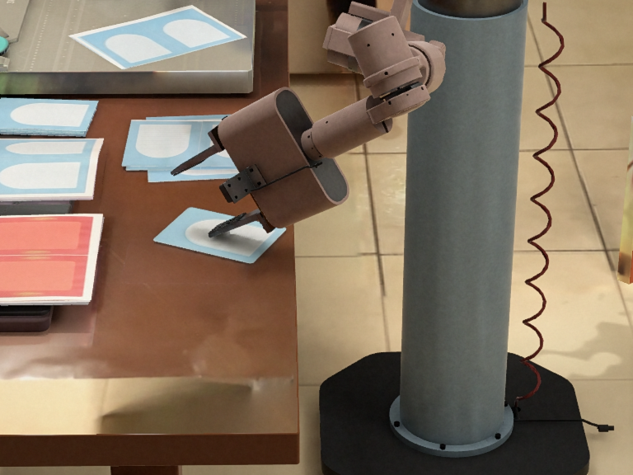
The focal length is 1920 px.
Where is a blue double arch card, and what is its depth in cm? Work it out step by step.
Position in the image: (163, 144)
Opposite edges: (126, 143), (199, 143)
Span in the image = 199 − 126 = 73 px
Physical span ≈ 9.8 cm
Distance = focal length × physical span ÷ span in the image = 1920 × 9.8 ÷ 73 = 257.8 cm
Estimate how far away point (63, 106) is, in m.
2.656
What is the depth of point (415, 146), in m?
2.961
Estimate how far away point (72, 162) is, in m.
2.459
